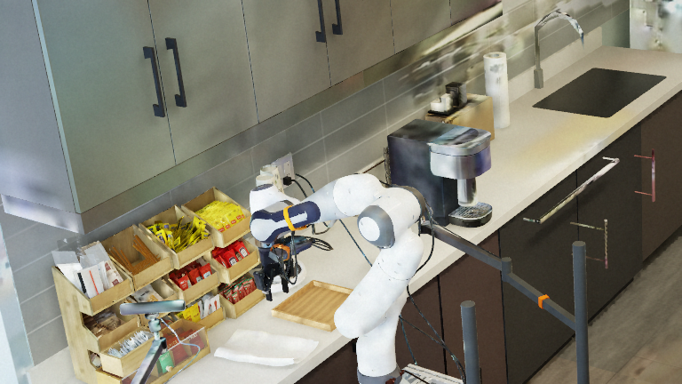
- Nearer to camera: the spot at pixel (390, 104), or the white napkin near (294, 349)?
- the white napkin near (294, 349)
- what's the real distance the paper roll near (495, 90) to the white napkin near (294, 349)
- 6.4 feet
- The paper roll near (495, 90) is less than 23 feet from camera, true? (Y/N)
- Y
